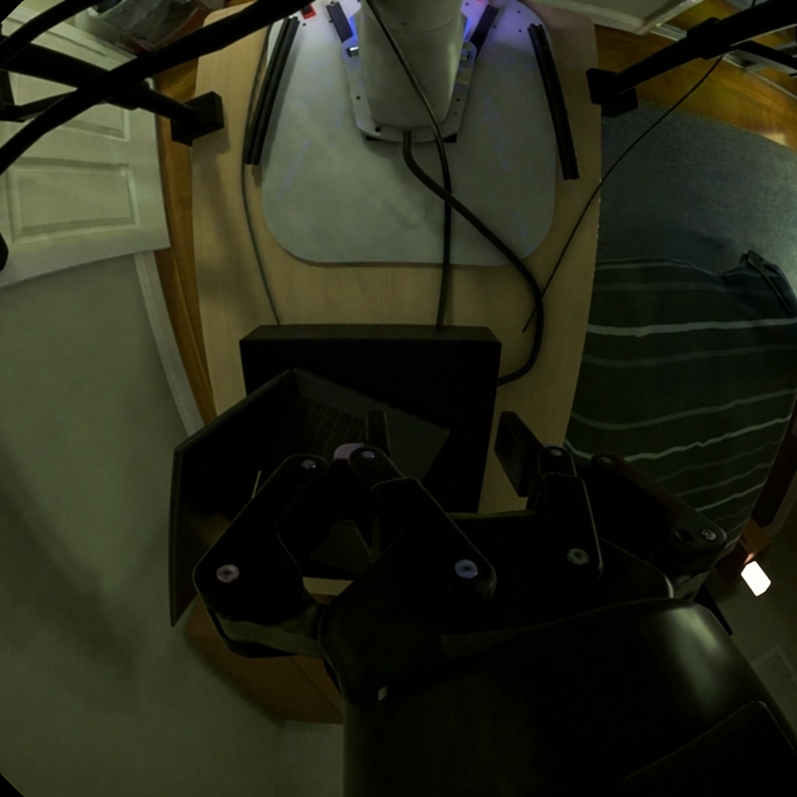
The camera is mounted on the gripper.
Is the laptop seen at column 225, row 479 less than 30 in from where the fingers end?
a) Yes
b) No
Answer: a) Yes
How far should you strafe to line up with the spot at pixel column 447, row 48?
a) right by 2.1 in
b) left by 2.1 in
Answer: a) right by 2.1 in
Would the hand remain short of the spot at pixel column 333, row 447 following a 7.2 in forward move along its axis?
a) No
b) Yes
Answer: b) Yes
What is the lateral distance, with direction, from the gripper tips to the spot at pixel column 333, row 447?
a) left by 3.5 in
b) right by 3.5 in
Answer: a) left by 3.5 in
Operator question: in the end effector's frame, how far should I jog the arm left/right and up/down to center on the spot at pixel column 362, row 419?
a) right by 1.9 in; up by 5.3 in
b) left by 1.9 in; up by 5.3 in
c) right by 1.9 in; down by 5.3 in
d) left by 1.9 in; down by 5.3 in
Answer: d) left by 1.9 in; down by 5.3 in
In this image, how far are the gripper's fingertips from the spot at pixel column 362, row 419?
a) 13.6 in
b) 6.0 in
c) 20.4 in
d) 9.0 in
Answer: a) 13.6 in
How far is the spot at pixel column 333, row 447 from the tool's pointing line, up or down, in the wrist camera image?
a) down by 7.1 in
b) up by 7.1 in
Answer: a) down by 7.1 in
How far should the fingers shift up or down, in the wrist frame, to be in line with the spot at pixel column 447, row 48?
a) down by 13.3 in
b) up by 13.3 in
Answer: b) up by 13.3 in
